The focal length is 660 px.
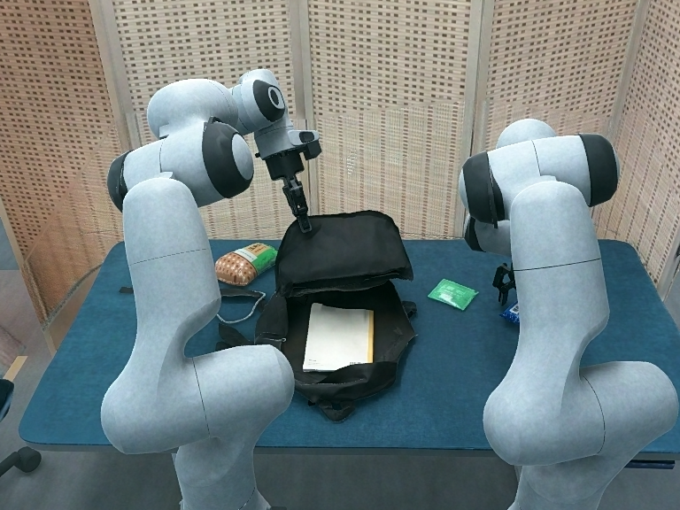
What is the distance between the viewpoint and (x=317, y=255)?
4.649 feet

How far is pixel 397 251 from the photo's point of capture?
1.44 m

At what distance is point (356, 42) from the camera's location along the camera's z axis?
169.0cm

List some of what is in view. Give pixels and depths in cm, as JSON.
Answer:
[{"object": "office chair", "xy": [27, 459], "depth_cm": 208.5}, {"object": "green flat packet", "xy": [465, 294], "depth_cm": 160.4}, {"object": "black backpack", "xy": [351, 275], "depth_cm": 141.7}, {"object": "notebook", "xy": [341, 336], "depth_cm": 147.9}]

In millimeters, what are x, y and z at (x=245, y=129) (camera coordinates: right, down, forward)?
(-187, -248, 1311)

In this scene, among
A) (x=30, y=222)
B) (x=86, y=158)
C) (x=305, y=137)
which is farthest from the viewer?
(x=30, y=222)

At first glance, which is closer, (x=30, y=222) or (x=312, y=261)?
(x=312, y=261)

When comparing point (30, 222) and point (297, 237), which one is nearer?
point (297, 237)

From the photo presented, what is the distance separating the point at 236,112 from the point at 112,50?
0.75 m

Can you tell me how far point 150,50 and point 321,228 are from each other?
27.44 inches

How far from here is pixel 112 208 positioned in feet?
6.43

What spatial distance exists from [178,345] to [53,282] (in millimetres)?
1548

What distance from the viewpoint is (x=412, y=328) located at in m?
1.49

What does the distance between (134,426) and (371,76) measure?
117.0 cm

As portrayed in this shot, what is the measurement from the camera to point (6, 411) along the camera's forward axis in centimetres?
175.9

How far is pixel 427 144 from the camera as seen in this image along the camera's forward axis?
1.74m

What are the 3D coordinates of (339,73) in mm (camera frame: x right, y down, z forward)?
(-1, -481, 1761)

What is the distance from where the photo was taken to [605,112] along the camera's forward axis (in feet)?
6.11
